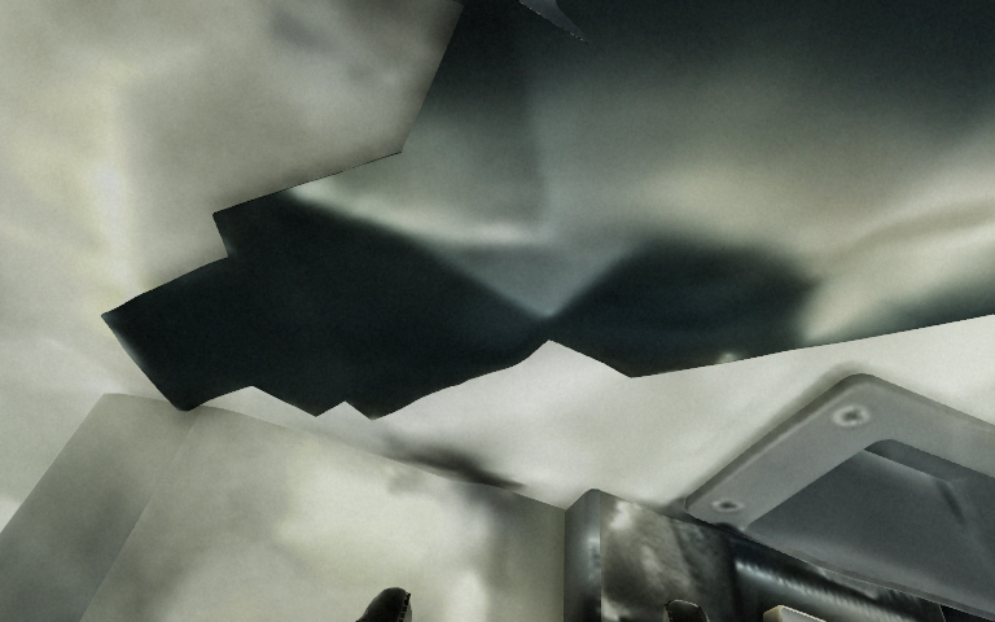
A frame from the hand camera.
<question>Sideways and up-down adjustment to point the claw at the surface at <968, 254>?</question>
<answer>0.072 m right, 0.043 m up</answer>
<question>The gripper should point straight at the surface at <395, 281>. How far must it move in each in-plane direction?</question>
<answer>0.028 m left, 0.032 m up</answer>
<question>left or right of the jaws: the grey plate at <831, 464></question>
<answer>Right</answer>
<question>Tell me the along-axis distance from the gripper's tips to the grey plate.</question>
<answer>Approx. 0.058 m</answer>
<question>How much reach is still needed along the approach axis to get level with the surface at <395, 281>?</question>
<answer>Approx. 0.049 m</answer>
<question>How far past the fingertips, in the pointing direction, is the surface at <158, 504>?</question>
<answer>Approx. 0.047 m</answer>
